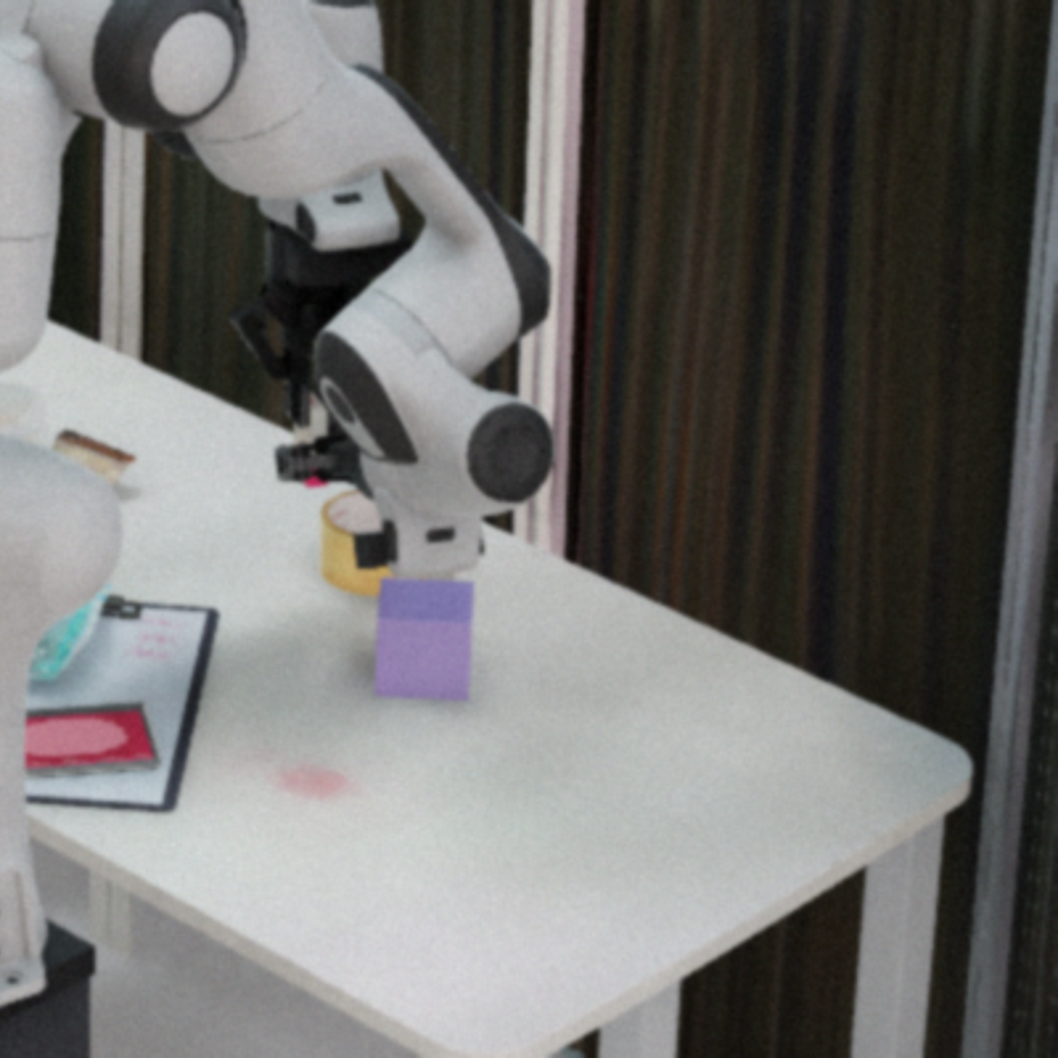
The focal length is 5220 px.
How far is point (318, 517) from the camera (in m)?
4.146
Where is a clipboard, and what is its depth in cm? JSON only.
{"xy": [181, 749], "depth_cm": 381.1}
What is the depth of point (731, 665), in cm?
394.1
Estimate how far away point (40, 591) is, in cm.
333.0
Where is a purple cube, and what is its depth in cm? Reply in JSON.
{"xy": [411, 665], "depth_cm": 387.5}
